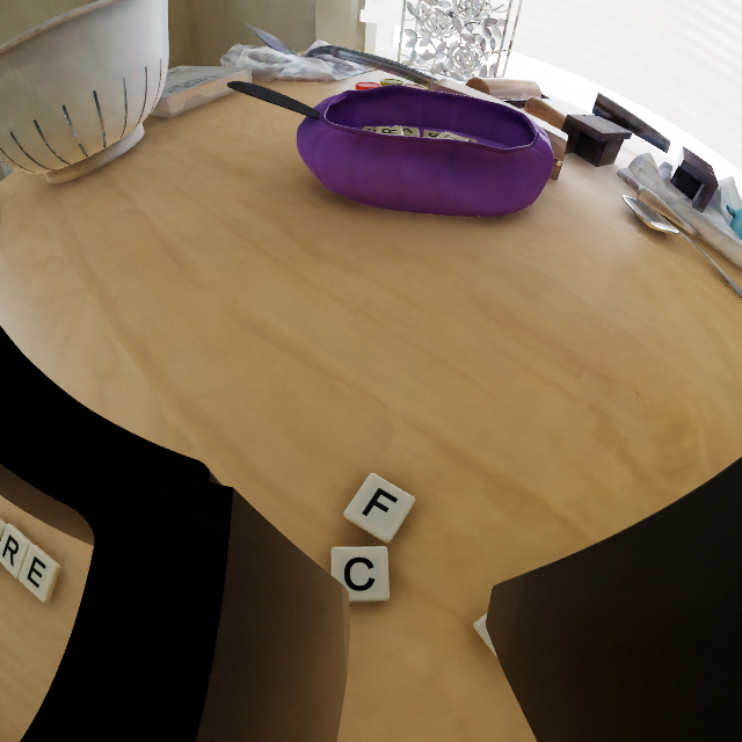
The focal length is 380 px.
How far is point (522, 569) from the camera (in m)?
0.12
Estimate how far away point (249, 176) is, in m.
0.24
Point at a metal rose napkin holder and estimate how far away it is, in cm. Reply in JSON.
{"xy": [426, 12], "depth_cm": 34.4}
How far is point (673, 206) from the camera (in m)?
0.27
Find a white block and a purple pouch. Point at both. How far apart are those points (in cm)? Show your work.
White block: pixel (386, 507), depth ≈ 12.4 cm
Purple pouch: pixel (507, 136), depth ≈ 24.8 cm
Offset across the image ≈ 25.5 cm
Depth offset = 24.8 − 12.4 = 12.4 cm
Straight-line distance = √(offset across the image² + depth offset²) = √(25.5² + 12.4²) = 28.4 cm
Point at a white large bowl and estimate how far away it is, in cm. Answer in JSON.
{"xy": [93, 59], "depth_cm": 16.2}
